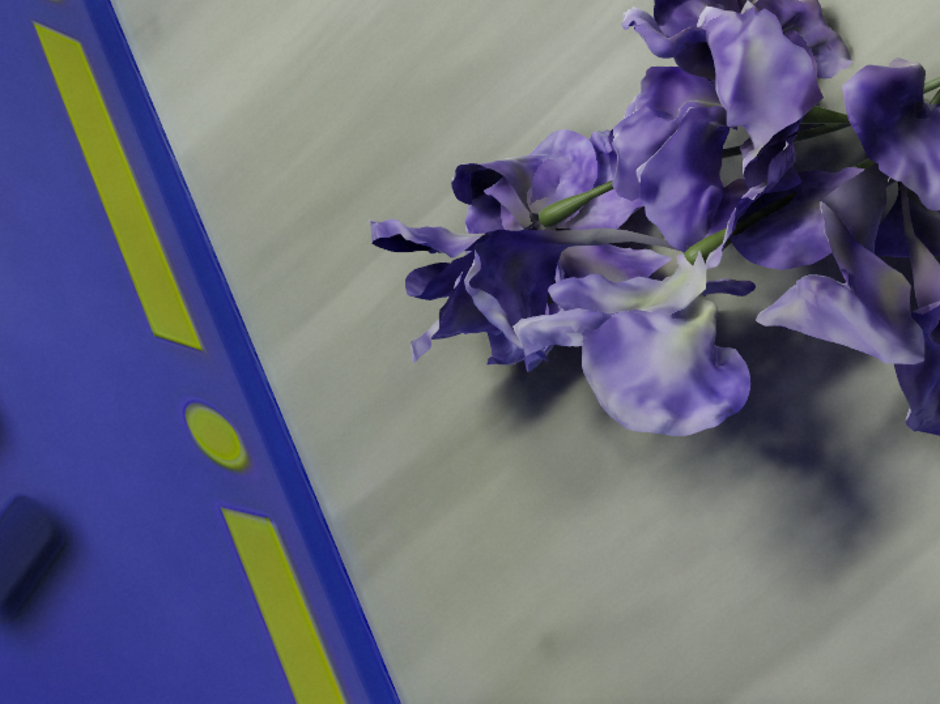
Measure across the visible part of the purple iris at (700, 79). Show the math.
Real size: about 9.9 cm
Opposite edges: (630, 9), (801, 180)
Apparent size = sqrt((801 - 630)^2 + (180 - 9)^2) = 242 px
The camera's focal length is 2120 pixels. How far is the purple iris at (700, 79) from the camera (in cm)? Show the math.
Distance from the camera = focal length * real size / apparent size = 2120 * 9.9 / 242 = 86.7 cm
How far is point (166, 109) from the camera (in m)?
1.167
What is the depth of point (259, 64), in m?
1.137
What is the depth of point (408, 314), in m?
1.028
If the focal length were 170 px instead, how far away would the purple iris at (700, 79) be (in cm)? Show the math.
Distance from the camera = focal length * real size / apparent size = 170 * 9.9 / 242 = 7.0 cm
